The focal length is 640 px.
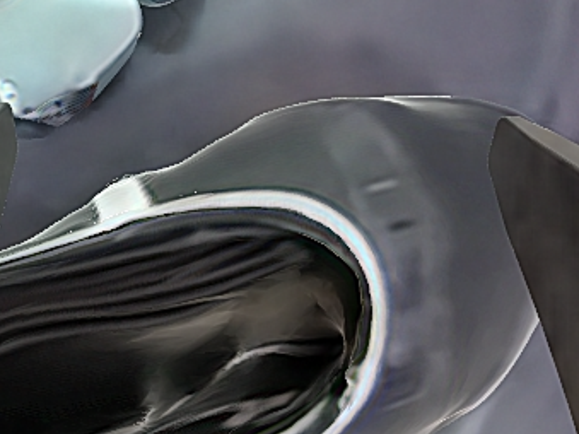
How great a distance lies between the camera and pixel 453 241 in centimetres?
20.9

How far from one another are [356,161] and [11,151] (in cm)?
11.6

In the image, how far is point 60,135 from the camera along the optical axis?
0.721 ft

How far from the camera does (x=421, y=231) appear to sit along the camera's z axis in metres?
0.200

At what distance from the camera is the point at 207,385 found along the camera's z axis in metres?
0.206

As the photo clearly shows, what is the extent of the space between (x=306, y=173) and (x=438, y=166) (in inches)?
1.74

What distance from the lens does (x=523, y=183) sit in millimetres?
103

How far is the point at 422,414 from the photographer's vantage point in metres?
0.241

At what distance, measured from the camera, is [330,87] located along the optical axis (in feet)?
0.867

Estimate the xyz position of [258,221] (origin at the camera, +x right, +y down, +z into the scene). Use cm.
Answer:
(-0.9, 0.1, 18.3)

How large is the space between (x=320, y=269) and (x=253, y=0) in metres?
0.118

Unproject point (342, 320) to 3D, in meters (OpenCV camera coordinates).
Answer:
(0.018, 0.035, 0.218)

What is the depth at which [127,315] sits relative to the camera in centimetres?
16.6

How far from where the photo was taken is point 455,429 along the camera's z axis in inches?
11.33

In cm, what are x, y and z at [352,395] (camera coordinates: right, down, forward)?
(2.3, 6.2, 21.9)
